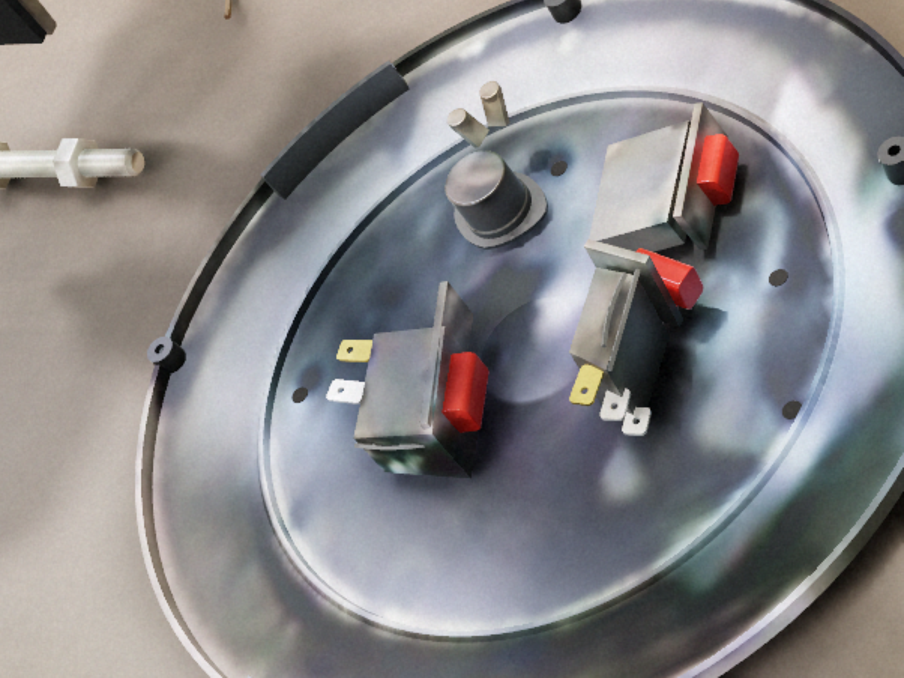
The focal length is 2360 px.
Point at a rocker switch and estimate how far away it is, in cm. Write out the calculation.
Position in the image: (699, 160)
Opposite edges: (603, 163), (732, 190)
Size in the image = sqrt((732 - 603)^2 + (190 - 163)^2) = 132 px
Physical size ≈ 3.0 cm
Distance = focal length * physical size / size in the image = 2360 * 3.0 / 132 = 53.6 cm
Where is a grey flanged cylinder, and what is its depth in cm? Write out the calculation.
Position in the image: (488, 211)
Opposite edges: (455, 164), (525, 235)
Size in the image = sqrt((525 - 455)^2 + (235 - 164)^2) = 100 px
Physical size ≈ 2.3 cm
Distance = focal length * physical size / size in the image = 2360 * 2.3 / 100 = 54.3 cm
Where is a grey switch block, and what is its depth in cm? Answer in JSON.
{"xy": [437, 375], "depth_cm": 50.0}
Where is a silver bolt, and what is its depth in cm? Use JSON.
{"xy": [84, 164], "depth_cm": 62.6}
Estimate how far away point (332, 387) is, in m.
0.526
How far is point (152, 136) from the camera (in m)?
0.633
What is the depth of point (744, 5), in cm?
53.8
